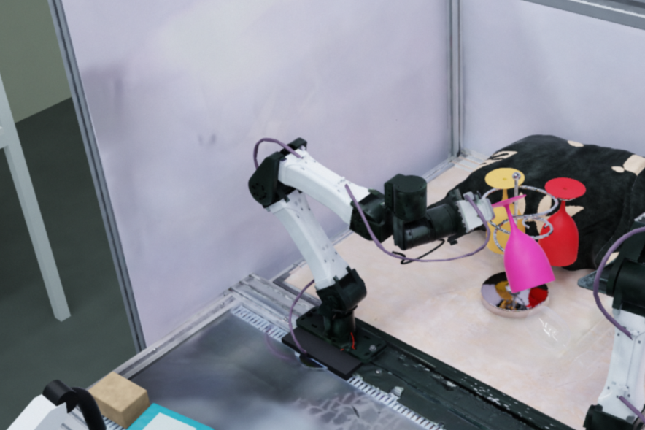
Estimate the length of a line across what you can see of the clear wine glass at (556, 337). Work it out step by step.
Physical size ≈ 17.0 cm
Edge pixels: (530, 311), (592, 373)
Size in the image = sqrt((592 - 530)^2 + (373 - 311)^2) = 88 px
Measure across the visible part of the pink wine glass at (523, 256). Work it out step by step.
Physical size ≈ 16.7 cm
Edge pixels: (506, 200), (533, 287)
Size in the image = sqrt((533 - 506)^2 + (287 - 200)^2) = 91 px
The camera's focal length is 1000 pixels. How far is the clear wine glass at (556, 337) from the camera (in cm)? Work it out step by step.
Distance from the camera = focal length * physical size / size in the image = 1000 * 17.0 / 88 = 193.2 cm
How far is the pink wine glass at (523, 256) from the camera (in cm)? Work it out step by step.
Distance from the camera = focal length * physical size / size in the image = 1000 * 16.7 / 91 = 183.5 cm
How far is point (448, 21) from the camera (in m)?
2.464
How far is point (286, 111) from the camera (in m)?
2.172
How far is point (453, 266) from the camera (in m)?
2.242
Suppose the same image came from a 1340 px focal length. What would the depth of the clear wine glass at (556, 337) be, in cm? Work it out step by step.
Distance from the camera = focal length * physical size / size in the image = 1340 * 17.0 / 88 = 258.9 cm
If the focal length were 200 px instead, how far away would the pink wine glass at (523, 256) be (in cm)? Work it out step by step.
Distance from the camera = focal length * physical size / size in the image = 200 * 16.7 / 91 = 36.7 cm
